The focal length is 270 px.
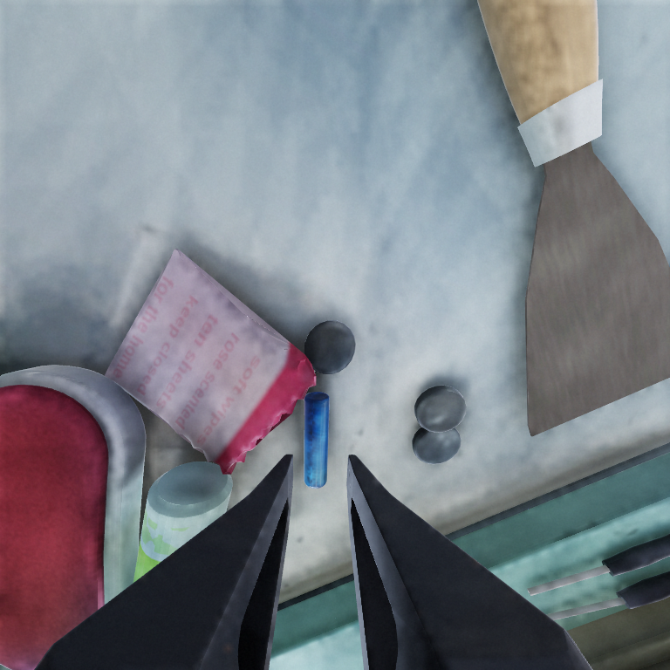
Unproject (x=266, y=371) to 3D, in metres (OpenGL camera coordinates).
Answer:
(-0.025, -0.013, -0.098)

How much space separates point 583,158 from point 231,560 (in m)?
0.145

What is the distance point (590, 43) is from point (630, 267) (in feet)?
0.236

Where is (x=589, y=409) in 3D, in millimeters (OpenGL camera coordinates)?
(109, -32, -115)

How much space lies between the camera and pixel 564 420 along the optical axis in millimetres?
116

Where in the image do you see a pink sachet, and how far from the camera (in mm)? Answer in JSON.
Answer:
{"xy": [205, 336], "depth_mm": 100}

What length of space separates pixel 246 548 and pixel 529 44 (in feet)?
0.462

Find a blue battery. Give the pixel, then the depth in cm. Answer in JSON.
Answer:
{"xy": [314, 451], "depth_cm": 11.1}

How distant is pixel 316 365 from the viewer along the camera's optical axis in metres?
0.108

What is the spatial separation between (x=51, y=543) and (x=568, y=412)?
0.210 m

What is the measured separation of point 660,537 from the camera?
11.9 cm

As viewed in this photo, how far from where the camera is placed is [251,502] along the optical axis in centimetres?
6.6

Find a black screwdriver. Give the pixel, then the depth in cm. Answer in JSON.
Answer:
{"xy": [635, 554], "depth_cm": 11.7}

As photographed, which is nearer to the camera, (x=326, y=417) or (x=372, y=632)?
(x=372, y=632)

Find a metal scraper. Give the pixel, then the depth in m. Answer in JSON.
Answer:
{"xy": [578, 357], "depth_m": 0.108}

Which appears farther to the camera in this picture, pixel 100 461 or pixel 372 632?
pixel 100 461

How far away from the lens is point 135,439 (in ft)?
0.341

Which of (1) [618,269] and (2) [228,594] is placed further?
(1) [618,269]

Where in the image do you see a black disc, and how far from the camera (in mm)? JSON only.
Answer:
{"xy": [324, 342], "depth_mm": 105}

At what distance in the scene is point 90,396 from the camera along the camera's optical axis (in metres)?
0.094

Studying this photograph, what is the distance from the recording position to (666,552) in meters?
0.115

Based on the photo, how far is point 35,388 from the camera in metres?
0.090
